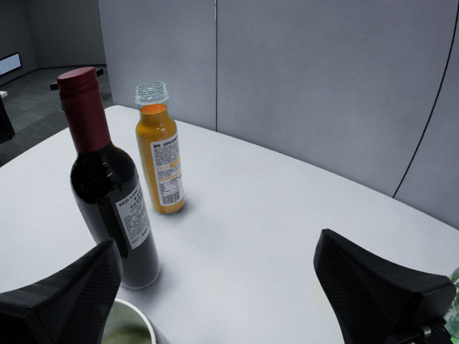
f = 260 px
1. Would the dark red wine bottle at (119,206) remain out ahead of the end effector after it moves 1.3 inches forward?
yes
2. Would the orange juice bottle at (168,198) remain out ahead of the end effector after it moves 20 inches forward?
no
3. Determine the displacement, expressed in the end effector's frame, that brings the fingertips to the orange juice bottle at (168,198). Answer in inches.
left by 2.4 inches, down by 2.5 inches, forward by 8.9 inches
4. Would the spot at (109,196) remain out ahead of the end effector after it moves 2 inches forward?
yes
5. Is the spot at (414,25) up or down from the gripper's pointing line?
up
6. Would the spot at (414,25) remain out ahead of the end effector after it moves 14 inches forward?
no
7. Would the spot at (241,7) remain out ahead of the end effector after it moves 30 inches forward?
no
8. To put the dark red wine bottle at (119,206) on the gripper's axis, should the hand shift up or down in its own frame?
down
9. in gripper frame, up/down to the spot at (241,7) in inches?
up by 9.6 inches
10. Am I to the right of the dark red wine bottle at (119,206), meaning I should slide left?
yes
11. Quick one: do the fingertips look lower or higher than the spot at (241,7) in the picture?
lower
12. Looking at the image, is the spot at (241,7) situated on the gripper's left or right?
right
